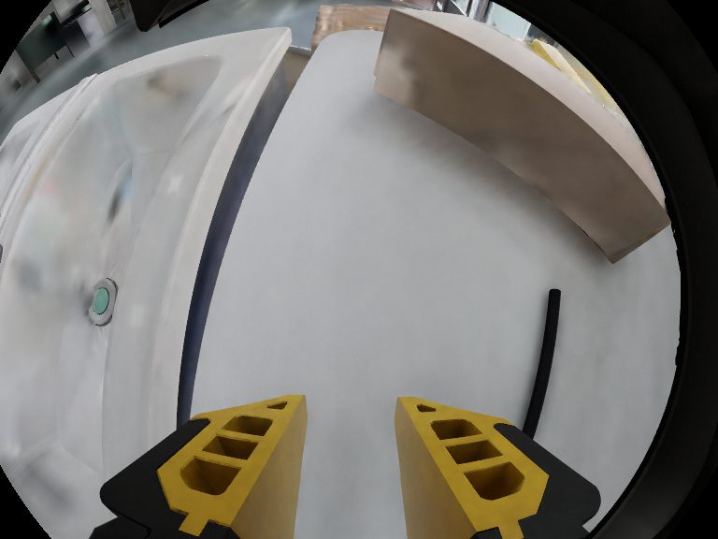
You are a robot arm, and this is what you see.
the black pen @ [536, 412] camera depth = 14.2 cm
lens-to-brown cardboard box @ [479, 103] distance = 17.1 cm
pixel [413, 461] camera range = 6.1 cm
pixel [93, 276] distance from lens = 25.5 cm
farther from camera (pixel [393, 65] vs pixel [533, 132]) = pixel [393, 65]
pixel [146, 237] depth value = 15.2 cm
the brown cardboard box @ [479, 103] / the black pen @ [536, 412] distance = 22.0 cm
